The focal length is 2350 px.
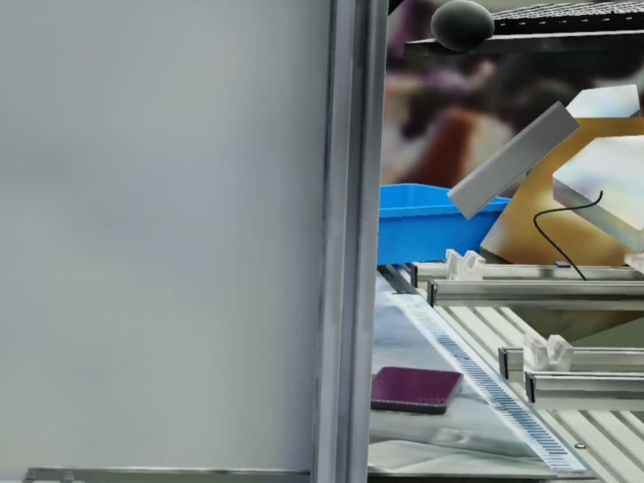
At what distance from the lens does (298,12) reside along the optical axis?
182.3cm

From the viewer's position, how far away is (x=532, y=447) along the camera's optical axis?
2.025m

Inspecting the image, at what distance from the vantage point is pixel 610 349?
2324 millimetres

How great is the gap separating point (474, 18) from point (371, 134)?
0.215 metres

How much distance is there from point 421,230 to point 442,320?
1.254 feet

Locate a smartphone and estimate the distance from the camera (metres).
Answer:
[400,390], 2.169 metres

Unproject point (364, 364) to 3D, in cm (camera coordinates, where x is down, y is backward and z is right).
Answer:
(9.5, -181.2, 3.3)

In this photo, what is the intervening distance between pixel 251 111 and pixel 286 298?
5.97 inches

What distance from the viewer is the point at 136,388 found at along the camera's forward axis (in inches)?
72.96

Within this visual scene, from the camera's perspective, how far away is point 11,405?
184.1cm

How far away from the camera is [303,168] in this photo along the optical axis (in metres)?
1.844

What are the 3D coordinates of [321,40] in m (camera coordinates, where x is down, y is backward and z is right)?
(-0.156, -1.829, -0.001)

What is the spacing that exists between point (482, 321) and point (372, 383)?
1.629 feet

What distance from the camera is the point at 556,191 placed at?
289.5cm

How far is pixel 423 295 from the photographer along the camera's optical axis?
9.145 feet

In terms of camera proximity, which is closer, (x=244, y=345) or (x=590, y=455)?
(x=244, y=345)

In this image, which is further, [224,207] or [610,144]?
[610,144]
